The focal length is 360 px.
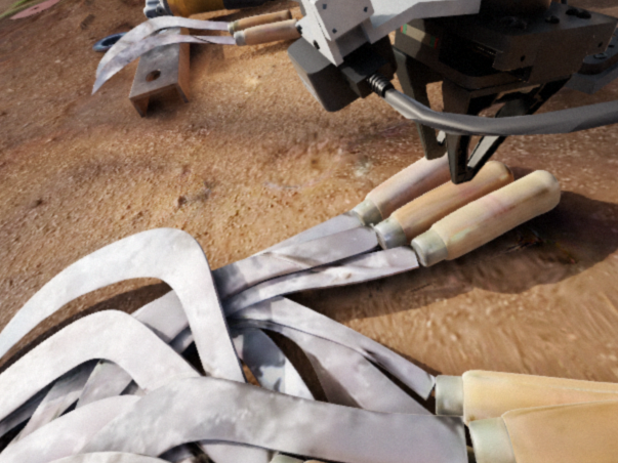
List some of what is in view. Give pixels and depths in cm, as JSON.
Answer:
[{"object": "sickle", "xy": [275, 427], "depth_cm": 19.3}, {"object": "rusty metal bar", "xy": [177, 55], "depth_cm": 62.8}]

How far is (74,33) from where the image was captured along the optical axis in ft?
3.143

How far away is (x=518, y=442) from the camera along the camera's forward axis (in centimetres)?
14.3

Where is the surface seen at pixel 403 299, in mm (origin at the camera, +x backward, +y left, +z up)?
(-259, -68, -48)

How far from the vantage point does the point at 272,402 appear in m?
0.201

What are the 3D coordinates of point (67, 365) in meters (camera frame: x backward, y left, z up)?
(-0.280, 0.171, -0.095)

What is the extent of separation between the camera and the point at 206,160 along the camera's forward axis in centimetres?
45.3

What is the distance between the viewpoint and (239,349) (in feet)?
0.855

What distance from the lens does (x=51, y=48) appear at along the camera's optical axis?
3.012 ft

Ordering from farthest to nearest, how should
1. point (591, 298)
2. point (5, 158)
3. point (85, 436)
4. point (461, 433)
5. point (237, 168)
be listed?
point (5, 158)
point (237, 168)
point (85, 436)
point (591, 298)
point (461, 433)

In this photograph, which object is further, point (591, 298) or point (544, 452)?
point (591, 298)

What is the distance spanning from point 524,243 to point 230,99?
453 millimetres

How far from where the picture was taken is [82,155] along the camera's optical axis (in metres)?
0.546

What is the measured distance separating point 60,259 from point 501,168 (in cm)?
43.3

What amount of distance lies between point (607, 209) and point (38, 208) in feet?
1.961

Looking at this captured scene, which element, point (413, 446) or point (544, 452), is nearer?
point (544, 452)

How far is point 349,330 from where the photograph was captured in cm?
23.7

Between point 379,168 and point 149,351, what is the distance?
0.812 ft
